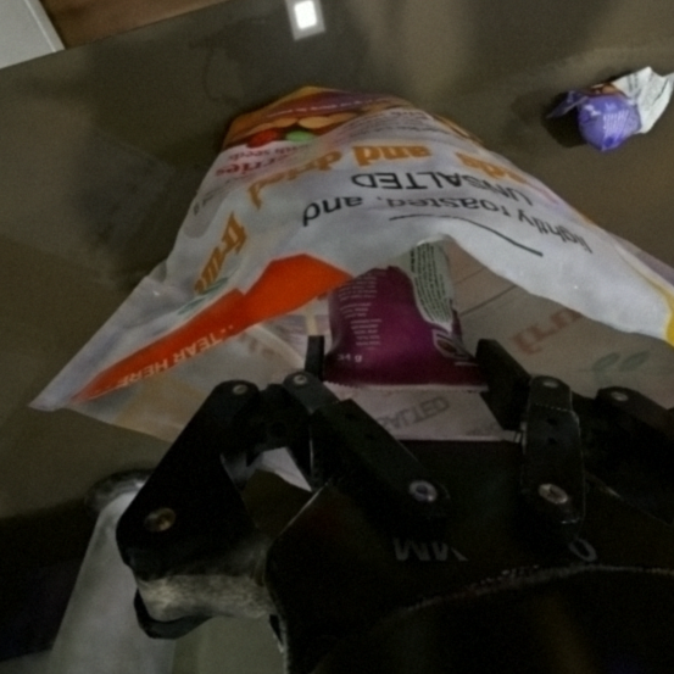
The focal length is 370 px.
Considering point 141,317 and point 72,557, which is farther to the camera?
point 72,557

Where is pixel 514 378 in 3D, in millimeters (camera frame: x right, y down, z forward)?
(61, 14, 129)

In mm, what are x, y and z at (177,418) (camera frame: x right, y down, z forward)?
(-61, 31, 141)

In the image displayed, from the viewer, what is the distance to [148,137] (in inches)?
11.30

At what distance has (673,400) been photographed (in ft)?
0.465

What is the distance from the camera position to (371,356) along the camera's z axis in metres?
0.151

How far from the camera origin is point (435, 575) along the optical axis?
0.205ft

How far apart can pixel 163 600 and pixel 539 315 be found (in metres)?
0.211

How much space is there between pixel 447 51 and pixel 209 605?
36.1 cm

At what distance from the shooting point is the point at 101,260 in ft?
1.101

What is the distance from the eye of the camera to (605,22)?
11.59 inches

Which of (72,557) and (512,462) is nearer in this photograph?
(512,462)

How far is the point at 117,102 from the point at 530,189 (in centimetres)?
29.0

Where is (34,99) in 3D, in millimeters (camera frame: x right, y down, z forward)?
(-212, -167, 263)

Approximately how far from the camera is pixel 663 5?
0.966 ft

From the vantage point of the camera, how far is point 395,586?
0.060m

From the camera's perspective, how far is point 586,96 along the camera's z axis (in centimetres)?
29.2

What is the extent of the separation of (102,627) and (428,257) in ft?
1.603

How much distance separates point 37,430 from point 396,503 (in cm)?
53.4

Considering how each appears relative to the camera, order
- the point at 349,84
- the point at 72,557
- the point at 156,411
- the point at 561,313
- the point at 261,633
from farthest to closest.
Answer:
1. the point at 72,557
2. the point at 261,633
3. the point at 349,84
4. the point at 561,313
5. the point at 156,411

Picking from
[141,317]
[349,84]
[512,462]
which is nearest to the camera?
[512,462]

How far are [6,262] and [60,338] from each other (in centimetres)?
8.4

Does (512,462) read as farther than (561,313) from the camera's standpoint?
No
